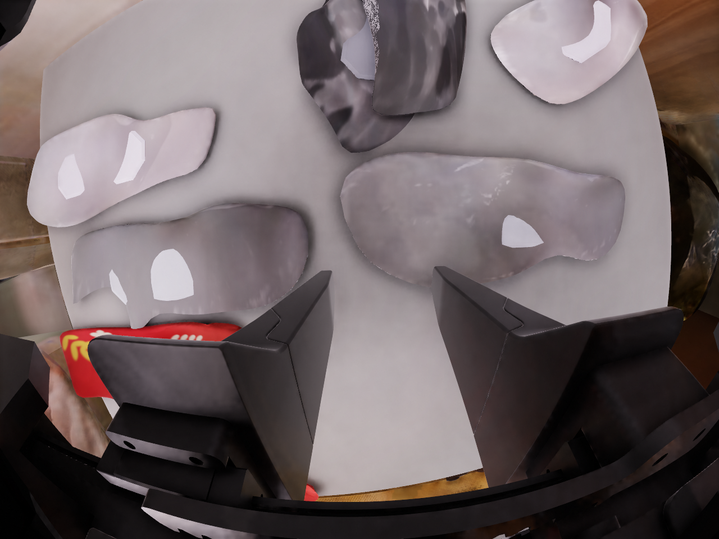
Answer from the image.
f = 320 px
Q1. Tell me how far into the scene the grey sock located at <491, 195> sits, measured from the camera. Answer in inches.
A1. 5.4

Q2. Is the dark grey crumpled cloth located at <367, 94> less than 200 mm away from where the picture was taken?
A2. Yes.

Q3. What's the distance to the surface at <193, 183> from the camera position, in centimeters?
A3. 13.9

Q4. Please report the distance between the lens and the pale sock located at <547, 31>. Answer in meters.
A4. 0.117

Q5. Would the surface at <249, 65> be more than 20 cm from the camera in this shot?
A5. No.

